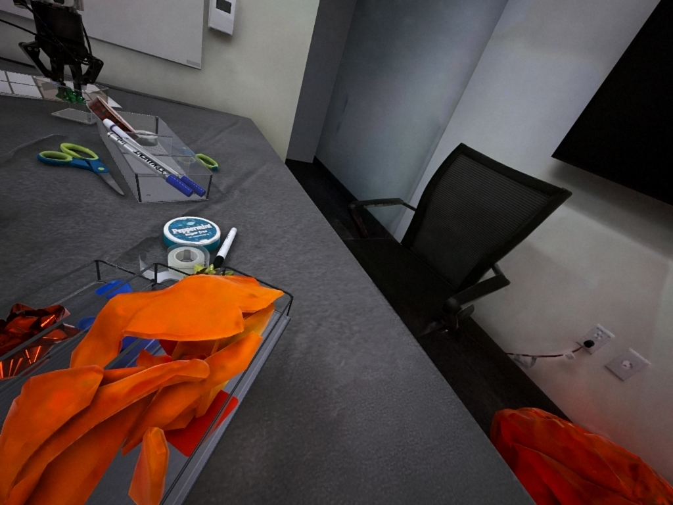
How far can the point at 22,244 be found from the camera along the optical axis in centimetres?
33.6

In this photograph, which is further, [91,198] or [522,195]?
[522,195]

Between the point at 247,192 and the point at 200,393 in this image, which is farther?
the point at 247,192

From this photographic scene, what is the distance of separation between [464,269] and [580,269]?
55.3 cm

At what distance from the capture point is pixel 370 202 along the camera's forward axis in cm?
116.3

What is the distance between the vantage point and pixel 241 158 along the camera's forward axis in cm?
79.3

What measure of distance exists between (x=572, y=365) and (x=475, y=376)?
400 mm

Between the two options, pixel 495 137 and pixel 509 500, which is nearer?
pixel 509 500

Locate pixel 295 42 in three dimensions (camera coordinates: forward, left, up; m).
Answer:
(1.118, 0.165, 0.844)

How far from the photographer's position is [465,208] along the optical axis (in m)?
1.084

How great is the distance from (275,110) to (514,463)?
1.504 metres

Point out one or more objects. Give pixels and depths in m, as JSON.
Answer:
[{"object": "chair", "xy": [471, 196], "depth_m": 1.072}, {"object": "orange cloth", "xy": [45, 462], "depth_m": 0.111}]

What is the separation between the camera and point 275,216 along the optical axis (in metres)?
0.586

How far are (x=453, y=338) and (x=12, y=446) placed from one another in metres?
1.710

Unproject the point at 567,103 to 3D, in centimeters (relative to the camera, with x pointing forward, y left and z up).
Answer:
(122.4, -101.6, 65.5)

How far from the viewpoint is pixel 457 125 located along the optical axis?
169.6 centimetres

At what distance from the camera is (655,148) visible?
91.9cm

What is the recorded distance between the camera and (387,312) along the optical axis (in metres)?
0.447
